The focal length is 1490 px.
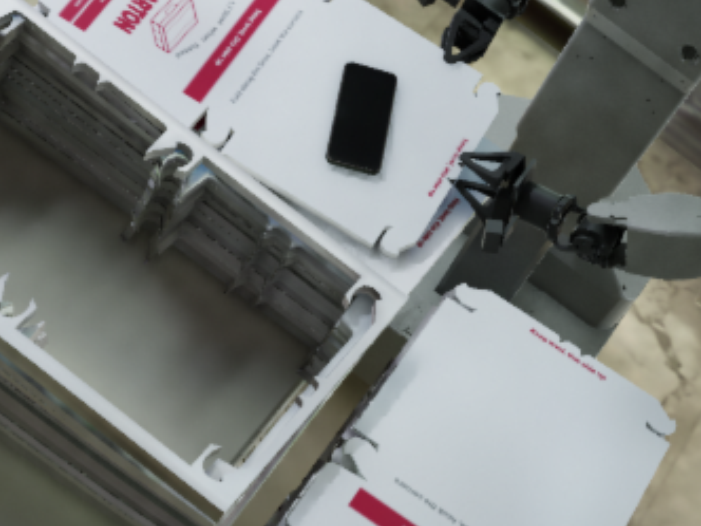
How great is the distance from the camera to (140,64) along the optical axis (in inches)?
82.50

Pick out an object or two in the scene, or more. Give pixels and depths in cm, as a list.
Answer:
- white printed box blank (262, 53): 214.5 cm

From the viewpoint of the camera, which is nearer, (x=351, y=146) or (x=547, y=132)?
(x=351, y=146)

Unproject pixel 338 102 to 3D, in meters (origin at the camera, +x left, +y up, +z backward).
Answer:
(0.016, 0.227, -2.126)

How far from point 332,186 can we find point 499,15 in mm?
385

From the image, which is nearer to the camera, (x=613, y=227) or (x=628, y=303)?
(x=613, y=227)

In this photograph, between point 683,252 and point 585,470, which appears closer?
point 585,470

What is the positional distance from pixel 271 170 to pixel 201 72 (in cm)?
17.3

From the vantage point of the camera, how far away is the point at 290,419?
5.633ft

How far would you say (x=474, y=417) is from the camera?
1.83 m

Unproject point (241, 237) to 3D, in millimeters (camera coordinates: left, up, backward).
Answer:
(138, 32, -1917)

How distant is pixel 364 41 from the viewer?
2191 millimetres

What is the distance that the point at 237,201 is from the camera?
1.86m

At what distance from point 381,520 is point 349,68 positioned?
72.4cm

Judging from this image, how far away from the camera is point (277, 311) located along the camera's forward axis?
78.30 inches

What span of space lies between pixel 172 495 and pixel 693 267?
0.81 metres

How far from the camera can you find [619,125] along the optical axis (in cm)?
217.7

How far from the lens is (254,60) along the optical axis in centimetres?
213.8
